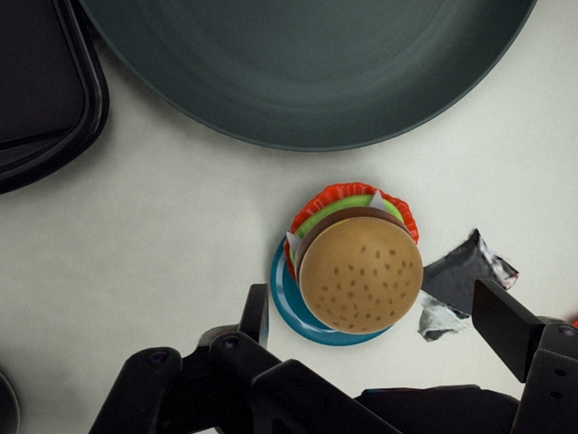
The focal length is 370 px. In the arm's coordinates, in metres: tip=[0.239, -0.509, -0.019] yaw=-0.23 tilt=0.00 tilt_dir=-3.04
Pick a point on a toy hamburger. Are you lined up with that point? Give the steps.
Toy hamburger: pixel (344, 247)
Going straight down, the gripper lands at: (363, 279)
Gap right in the image ≈ -0.009 m
Gap up in the image ≈ 0.015 m
Image right, in the arm's axes = (cos(yaw), sin(yaw)) = (cos(-0.23), sin(-0.23)) = (0.974, -0.228)
Image up, in the arm's axes = (-sin(yaw), cos(yaw)) = (0.228, 0.974)
Move = gap right × image right + gap up × image up = -0.009 × (0.974, -0.228) + 0.015 × (0.228, 0.974) = (-0.005, 0.017) m
Goal = tip + move = (0.239, -0.509) + (-0.005, 0.017) = (0.234, -0.492) m
Length of the move = √((-0.005)² + 0.017²) = 0.018 m
Lined up (within 0.02 m)? 0.018 < 0.02, so yes
